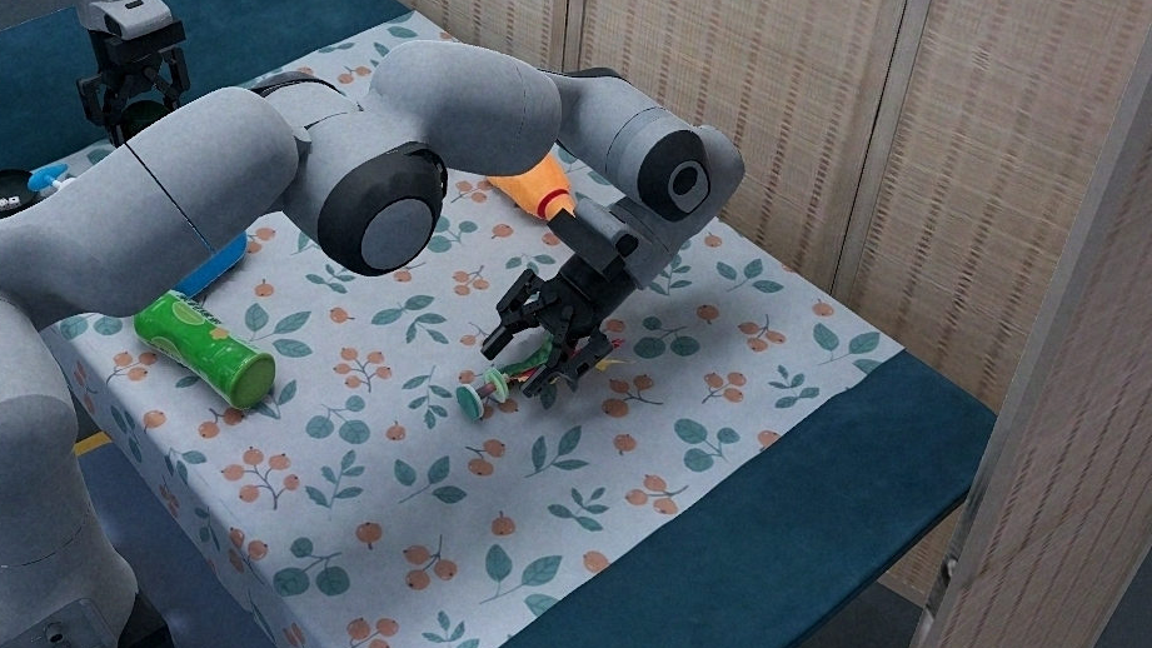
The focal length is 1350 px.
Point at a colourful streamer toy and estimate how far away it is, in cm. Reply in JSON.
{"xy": [469, 398], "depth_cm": 141.2}
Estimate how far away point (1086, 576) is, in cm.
164.1
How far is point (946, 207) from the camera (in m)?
1.68
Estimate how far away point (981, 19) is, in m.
1.51
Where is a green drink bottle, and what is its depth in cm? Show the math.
Location: (203, 339)
Opposite edges: (190, 368), (223, 322)
Apparent size = √((223 − 190)² + (368 − 322)²) = 57 px
Actual size ≈ 6.0 cm
Distance from the camera = focal length × actual size / apparent size = 1350 × 6.0 / 57 = 142.1 cm
